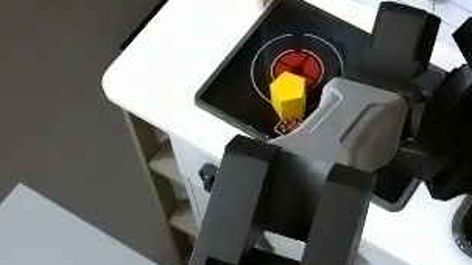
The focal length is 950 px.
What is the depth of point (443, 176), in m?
0.918
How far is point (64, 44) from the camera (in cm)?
181.5
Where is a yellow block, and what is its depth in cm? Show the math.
Location: (295, 94)
Endpoints: (287, 72), (287, 119)
Size in the image = 119 - 72 = 47 px
Real size ≈ 5.3 cm
Depth = focal length * real size / size in the image = 950 * 5.3 / 47 = 107.1 cm
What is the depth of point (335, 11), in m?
1.149
